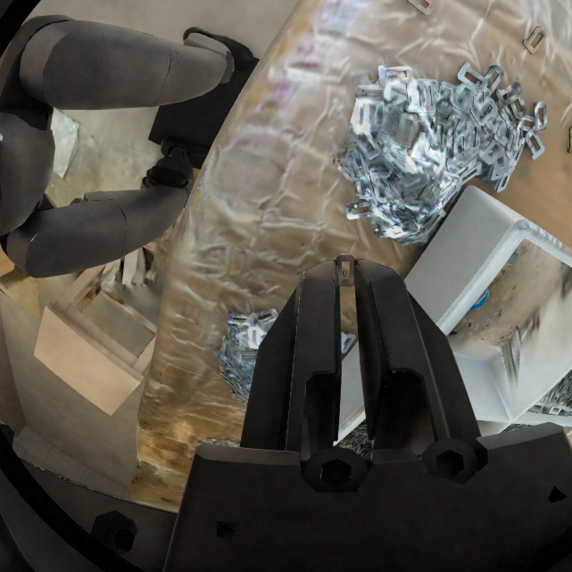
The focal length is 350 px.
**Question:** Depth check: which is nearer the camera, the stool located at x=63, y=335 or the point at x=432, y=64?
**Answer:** point at x=432, y=64

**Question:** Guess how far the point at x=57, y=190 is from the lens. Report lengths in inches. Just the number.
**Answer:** 44.6

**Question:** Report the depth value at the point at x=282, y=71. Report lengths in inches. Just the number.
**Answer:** 3.8

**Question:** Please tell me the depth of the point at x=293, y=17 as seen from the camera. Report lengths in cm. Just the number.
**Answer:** 8.8

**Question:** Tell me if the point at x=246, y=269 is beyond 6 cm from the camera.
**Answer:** yes

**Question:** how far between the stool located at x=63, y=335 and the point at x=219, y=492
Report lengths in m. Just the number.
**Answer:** 0.916

